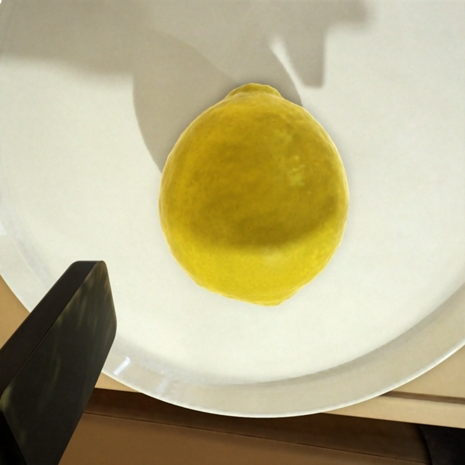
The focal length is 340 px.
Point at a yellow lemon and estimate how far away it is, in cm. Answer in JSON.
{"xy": [246, 209], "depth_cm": 9.6}
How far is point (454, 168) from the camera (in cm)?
14.4
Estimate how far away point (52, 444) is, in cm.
5.5
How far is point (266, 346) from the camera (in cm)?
19.0
